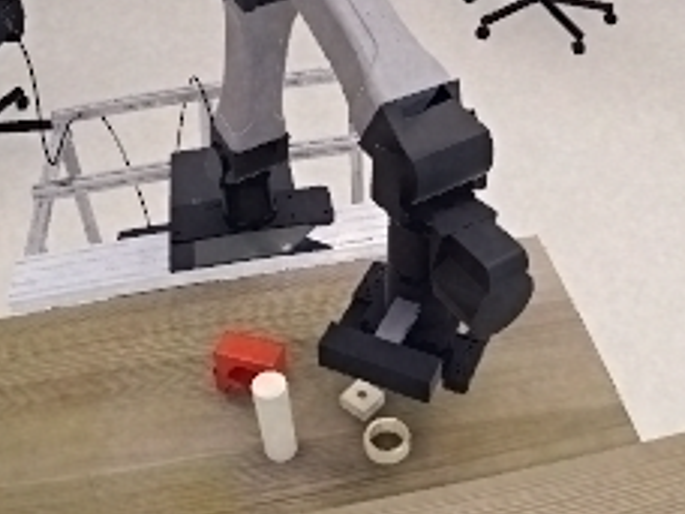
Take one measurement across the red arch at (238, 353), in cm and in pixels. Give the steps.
Actual span ≈ 6.6 cm
Endpoints: (213, 353), (284, 353)
Span in the image = 284 − 213 = 71 px
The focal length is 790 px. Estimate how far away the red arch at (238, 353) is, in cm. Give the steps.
Distance from the camera = focal length × actual span / span in the image = 790 × 6.6 / 71 = 73.4 cm
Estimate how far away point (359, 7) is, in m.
0.51
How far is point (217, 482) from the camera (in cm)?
67.2
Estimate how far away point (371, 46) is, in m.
0.51
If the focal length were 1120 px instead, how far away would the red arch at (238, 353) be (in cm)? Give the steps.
Distance from the camera = focal length × actual span / span in the image = 1120 × 6.6 / 71 = 104.1 cm
